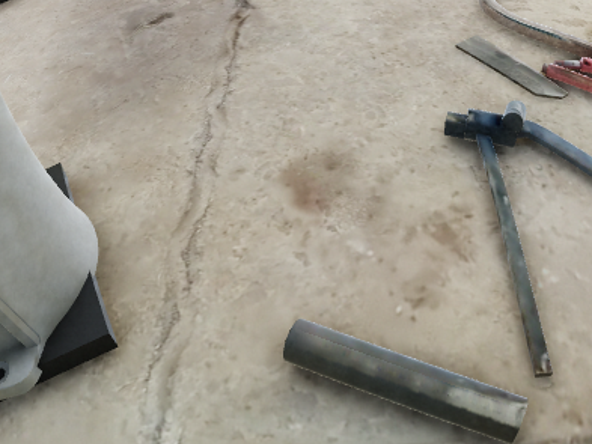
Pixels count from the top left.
depth reading for point column 395, row 360 (centimeters): 28.6
spatial distance the dark short pipe seen at column 448, row 402 to point column 68, row 318 (centimeters): 22.0
farther target (point column 565, row 145, the dark short pipe seen at column 448, row 402): point column 565, row 145
lens-to-point column 449, row 377 distance (centimeters): 27.8
